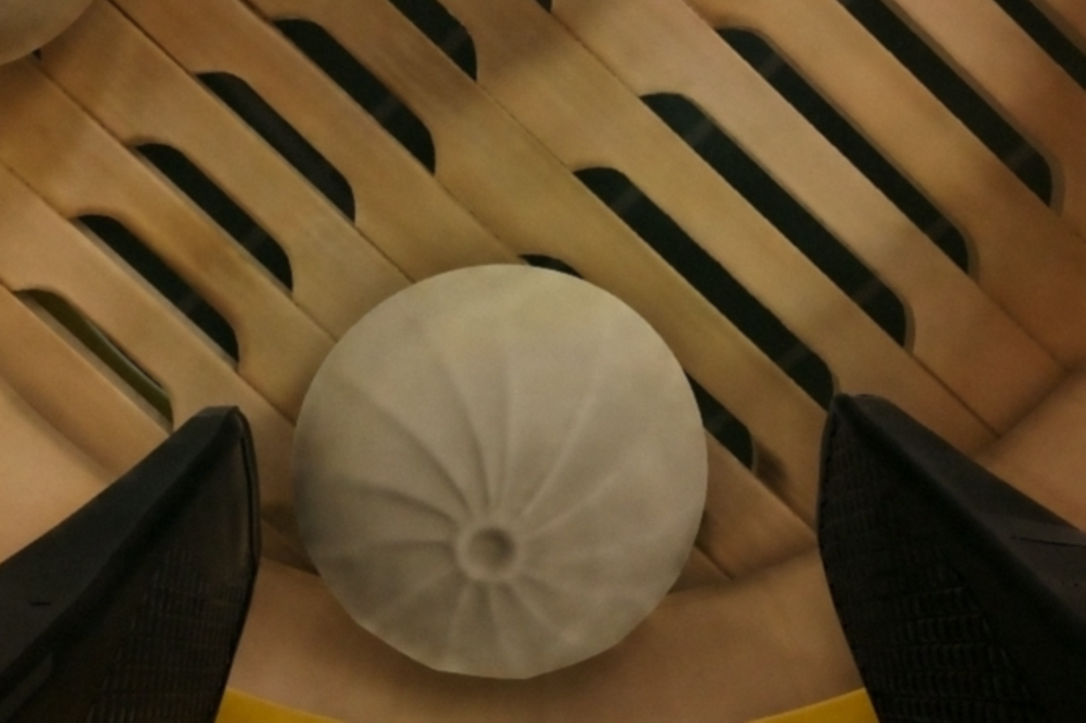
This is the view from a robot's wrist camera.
The breadth of the bun at [434, 499] is about 4.9 cm.
The range from the camera to the bun at [434, 499] is 10.3 cm.
